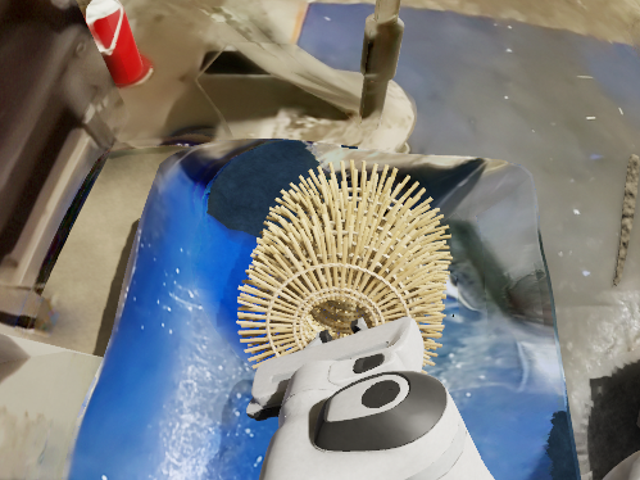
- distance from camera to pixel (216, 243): 73.5 cm
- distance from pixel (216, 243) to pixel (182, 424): 28.1 cm
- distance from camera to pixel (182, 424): 57.5 cm
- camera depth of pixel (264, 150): 70.6 cm
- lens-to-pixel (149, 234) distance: 61.9 cm
